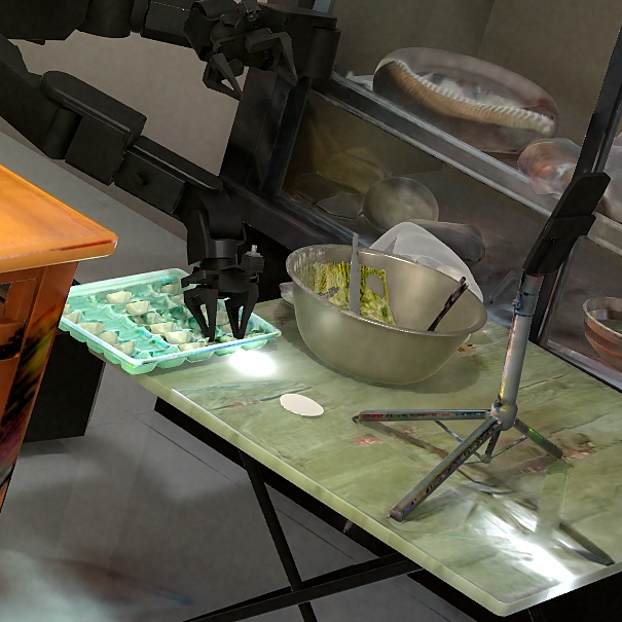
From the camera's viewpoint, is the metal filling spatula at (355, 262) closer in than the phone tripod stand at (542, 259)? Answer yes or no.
no
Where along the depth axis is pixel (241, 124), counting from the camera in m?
4.35
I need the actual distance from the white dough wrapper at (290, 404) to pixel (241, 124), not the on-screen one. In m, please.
0.97
